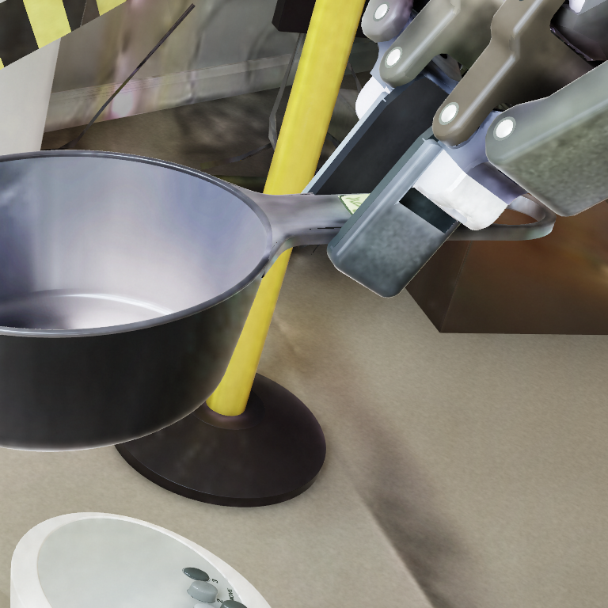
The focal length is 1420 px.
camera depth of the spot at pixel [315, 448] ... 2.2 metres
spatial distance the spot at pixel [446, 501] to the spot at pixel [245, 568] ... 0.4 metres
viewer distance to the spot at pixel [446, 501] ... 2.2 metres
